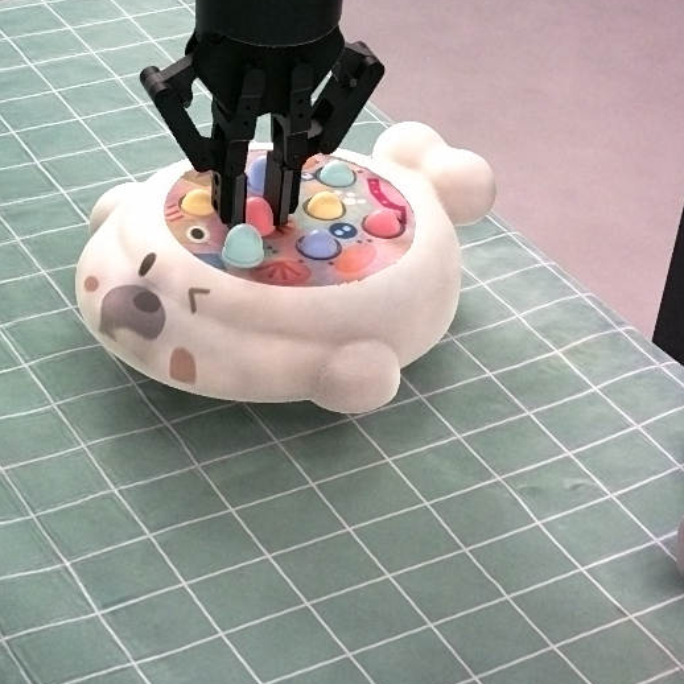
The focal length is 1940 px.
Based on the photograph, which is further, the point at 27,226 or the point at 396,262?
the point at 27,226

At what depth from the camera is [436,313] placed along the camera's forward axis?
1062 mm

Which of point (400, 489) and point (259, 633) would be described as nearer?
point (259, 633)

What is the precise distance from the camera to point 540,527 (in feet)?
3.329

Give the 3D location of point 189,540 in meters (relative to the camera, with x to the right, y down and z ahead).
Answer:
(-0.077, 0.100, 0.981)

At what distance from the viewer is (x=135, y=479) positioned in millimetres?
1014

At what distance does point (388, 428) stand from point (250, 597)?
158mm

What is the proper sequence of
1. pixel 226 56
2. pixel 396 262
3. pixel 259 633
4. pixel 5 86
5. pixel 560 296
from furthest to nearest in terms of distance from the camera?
pixel 5 86 → pixel 560 296 → pixel 396 262 → pixel 226 56 → pixel 259 633

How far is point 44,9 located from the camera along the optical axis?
1.421m

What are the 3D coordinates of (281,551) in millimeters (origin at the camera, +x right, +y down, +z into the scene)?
(-30, 106, 981)

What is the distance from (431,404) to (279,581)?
0.173 m

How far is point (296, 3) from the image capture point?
0.958 m

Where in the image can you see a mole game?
(354,332)

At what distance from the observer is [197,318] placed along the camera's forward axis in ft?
3.353

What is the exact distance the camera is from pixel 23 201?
1.217 m

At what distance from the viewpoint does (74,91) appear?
1.330 metres

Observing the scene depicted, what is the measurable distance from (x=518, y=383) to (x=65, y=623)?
31.8 cm

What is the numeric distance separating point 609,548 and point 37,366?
33.2 centimetres
